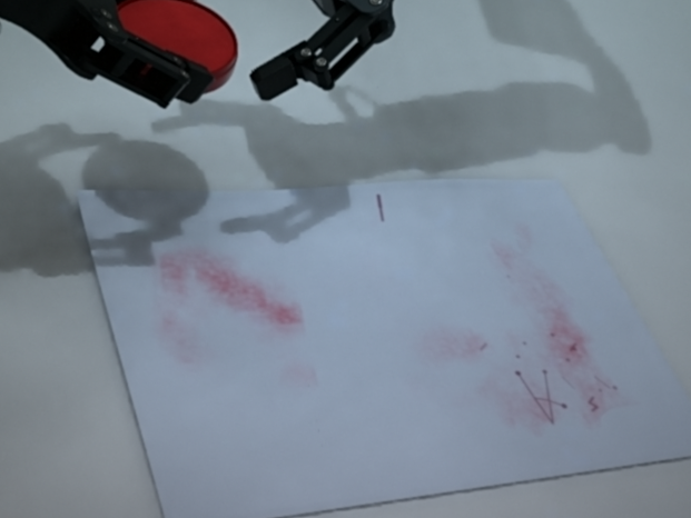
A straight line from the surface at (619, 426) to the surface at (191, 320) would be 224 millimeters long.
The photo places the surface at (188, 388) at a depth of 615 millimeters.
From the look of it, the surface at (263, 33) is 828 millimeters from the camera.
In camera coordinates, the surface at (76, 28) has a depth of 575 millimeters.
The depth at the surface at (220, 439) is 600 millimeters.
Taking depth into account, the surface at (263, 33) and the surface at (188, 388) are 294 millimeters apart.
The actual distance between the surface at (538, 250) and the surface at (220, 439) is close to 242 millimeters.
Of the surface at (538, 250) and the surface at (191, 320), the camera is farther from the surface at (538, 250).
